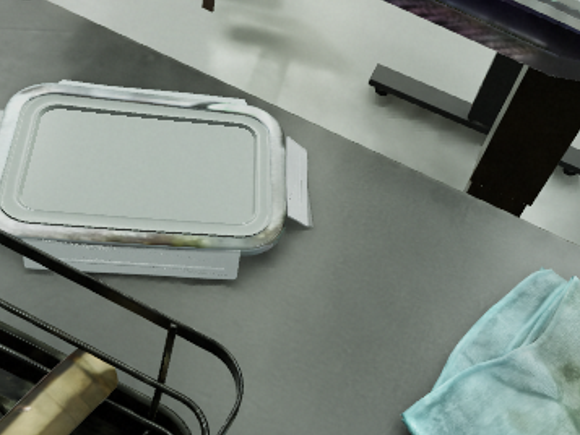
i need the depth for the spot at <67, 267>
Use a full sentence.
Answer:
The distance from the camera to the spot at <67, 267> comes out to 34.6 cm.
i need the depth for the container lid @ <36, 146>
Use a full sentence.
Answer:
The distance from the camera to the container lid @ <36, 146> comes out to 53.4 cm.
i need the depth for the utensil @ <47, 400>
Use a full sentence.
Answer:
The distance from the camera to the utensil @ <47, 400> comes out to 36.3 cm.
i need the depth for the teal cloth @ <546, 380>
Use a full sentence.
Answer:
The distance from the camera to the teal cloth @ <546, 380> comes out to 46.9 cm.
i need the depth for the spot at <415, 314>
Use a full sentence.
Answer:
The distance from the camera to the spot at <415, 314> comes out to 50.8 cm.
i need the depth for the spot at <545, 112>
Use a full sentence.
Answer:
The distance from the camera to the spot at <545, 112> comes out to 84.8 cm.
